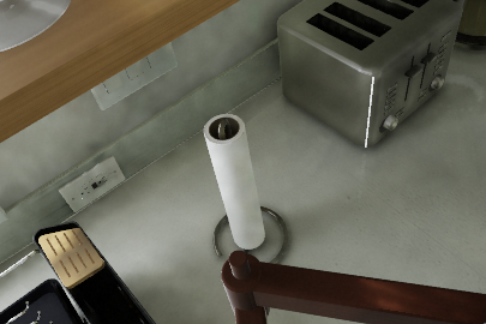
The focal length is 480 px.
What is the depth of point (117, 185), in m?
1.010
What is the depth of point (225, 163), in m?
0.679
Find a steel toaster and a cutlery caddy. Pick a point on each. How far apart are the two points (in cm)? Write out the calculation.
Steel toaster: pixel (355, 22), depth ≈ 94.5 cm
Cutlery caddy: pixel (78, 257), depth ≈ 69.7 cm
Offset in the image plane ≈ 62.6 cm
Depth offset = 94.5 - 69.7 = 24.8 cm
Total distance = √(offset in the image plane² + depth offset²) = √(62.6² + 24.8²) = 67.3 cm
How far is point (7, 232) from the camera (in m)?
0.902
